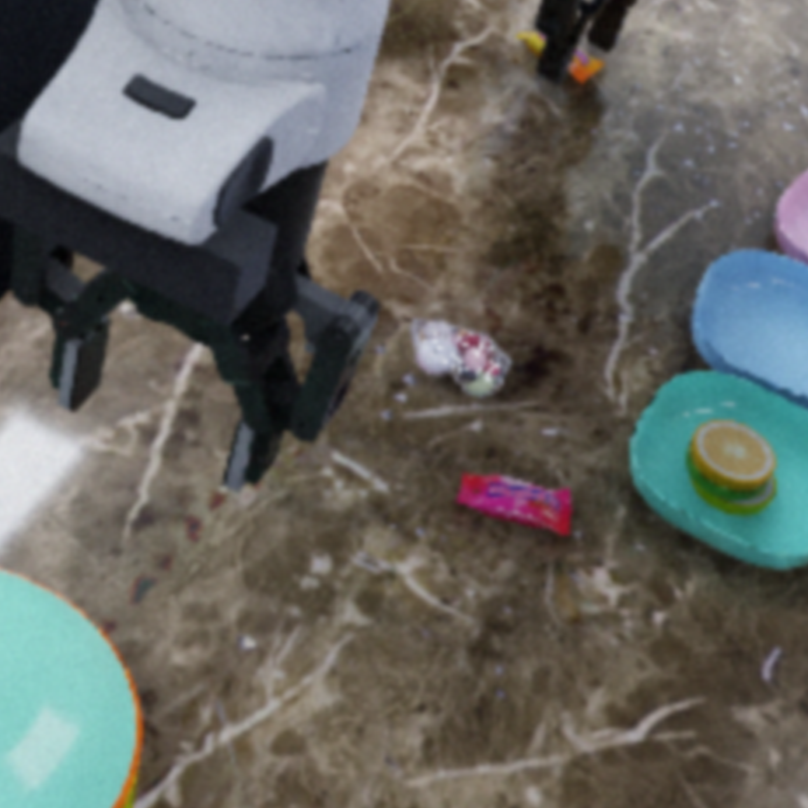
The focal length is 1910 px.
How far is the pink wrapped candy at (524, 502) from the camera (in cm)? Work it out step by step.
Actual size ≈ 6.1 cm
Edges: (461, 488), (569, 513)
Size in pixels = sqrt((569 - 461)^2 + (513 - 488)^2) = 111 px
Depth = focal length * actual size / size in pixels = 1910 * 6.1 / 111 = 105.0 cm
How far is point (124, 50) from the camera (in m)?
0.595
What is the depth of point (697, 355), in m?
1.198
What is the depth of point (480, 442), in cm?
108.5
